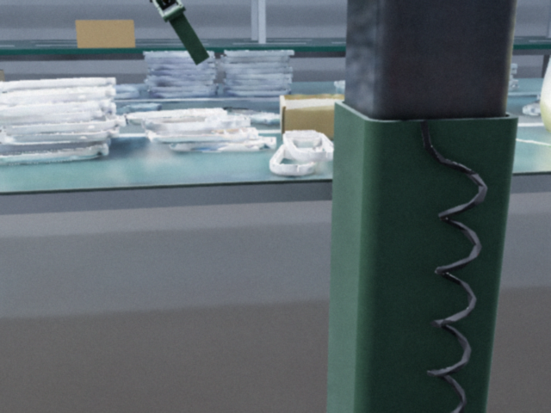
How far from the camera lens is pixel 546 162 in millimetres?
935

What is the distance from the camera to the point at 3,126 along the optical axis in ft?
3.02

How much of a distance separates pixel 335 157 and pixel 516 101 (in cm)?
105.4

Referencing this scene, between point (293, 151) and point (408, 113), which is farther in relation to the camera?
point (293, 151)

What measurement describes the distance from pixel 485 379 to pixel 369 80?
32.8cm

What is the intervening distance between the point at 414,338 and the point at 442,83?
246mm

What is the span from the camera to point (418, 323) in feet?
2.06

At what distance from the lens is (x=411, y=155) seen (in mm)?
577

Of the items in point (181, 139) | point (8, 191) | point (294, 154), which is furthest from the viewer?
point (181, 139)

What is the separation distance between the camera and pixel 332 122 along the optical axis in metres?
1.08

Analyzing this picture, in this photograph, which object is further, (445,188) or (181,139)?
(181,139)

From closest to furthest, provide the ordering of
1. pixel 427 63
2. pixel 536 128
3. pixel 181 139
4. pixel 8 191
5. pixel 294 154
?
1. pixel 427 63
2. pixel 8 191
3. pixel 294 154
4. pixel 181 139
5. pixel 536 128

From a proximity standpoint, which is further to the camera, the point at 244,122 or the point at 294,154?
the point at 244,122

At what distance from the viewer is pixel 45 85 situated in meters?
0.98

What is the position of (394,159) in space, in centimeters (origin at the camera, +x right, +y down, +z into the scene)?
(10.6, -4.2, 57.6)

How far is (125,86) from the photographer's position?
1.66 meters

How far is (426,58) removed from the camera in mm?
562

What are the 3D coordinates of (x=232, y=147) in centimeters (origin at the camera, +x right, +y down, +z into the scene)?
(-6.6, -9.1, 99.8)

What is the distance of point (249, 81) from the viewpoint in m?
1.61

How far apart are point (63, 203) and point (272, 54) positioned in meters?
0.92

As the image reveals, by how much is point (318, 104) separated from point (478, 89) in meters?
0.58

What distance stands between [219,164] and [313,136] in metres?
0.16

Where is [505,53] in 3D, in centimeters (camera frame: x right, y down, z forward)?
(20.4, -13.5, 57.2)
